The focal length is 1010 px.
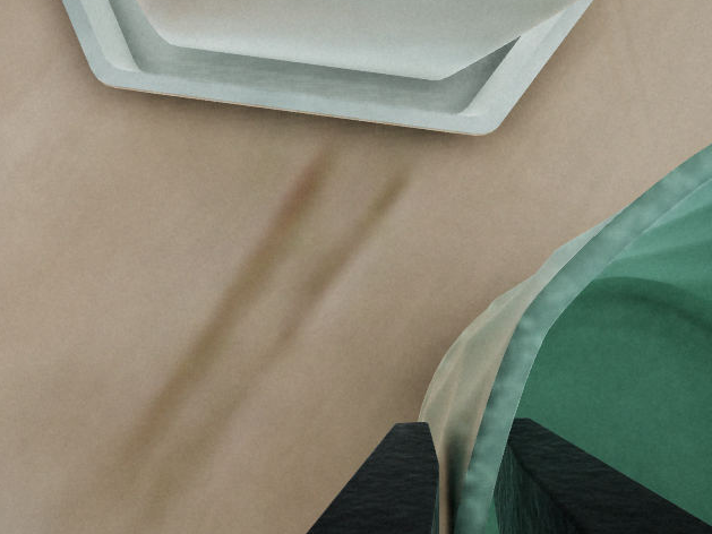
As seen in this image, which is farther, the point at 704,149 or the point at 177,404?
the point at 177,404

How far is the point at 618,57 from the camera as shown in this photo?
21.0cm

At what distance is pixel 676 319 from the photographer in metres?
0.18

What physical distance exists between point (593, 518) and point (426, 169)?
0.13 meters

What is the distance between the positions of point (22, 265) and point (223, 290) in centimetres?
3.9

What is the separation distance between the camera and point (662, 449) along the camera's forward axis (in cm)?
18.2

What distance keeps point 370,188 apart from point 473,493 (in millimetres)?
125

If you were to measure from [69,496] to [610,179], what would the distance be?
0.12 metres

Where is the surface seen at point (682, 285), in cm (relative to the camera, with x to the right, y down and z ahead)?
(5.7, 0.3, 17.5)

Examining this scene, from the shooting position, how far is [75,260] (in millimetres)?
200

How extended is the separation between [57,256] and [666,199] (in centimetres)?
14.2

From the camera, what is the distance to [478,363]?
114mm

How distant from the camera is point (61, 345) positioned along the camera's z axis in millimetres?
199

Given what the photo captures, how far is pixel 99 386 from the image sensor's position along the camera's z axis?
198 mm

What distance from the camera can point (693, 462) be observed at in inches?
7.16

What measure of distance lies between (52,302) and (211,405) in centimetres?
3.7

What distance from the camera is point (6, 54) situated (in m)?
0.20

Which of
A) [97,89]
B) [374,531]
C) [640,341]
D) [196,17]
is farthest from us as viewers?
[97,89]

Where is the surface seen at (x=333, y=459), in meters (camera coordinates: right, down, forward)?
(-0.004, 0.038, 0.200)

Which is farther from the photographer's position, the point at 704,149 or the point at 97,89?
the point at 97,89

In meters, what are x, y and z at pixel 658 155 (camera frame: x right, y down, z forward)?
(0.063, -0.023, 0.209)

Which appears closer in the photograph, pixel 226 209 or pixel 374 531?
pixel 374 531

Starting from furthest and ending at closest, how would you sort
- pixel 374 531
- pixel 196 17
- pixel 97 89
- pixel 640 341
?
pixel 97 89
pixel 640 341
pixel 196 17
pixel 374 531
